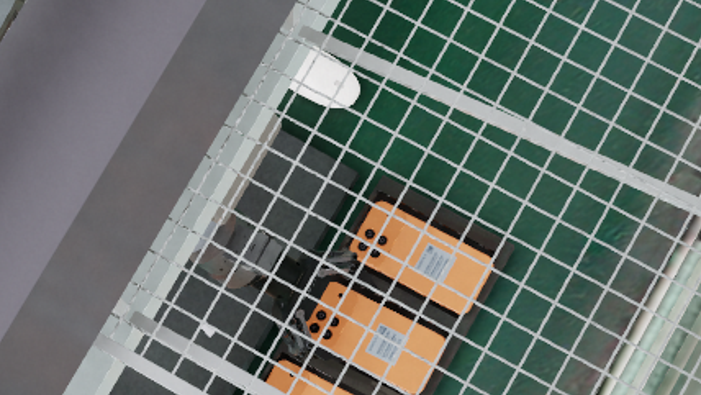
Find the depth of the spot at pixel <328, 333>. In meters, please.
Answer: 2.29 m
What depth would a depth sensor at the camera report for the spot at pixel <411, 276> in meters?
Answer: 2.30 m
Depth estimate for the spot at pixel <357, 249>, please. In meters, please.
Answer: 2.31 m
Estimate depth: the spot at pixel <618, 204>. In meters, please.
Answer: 2.31 m
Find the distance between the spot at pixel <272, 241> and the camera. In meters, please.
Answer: 2.06 m
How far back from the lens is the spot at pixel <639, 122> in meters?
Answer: 2.33 m
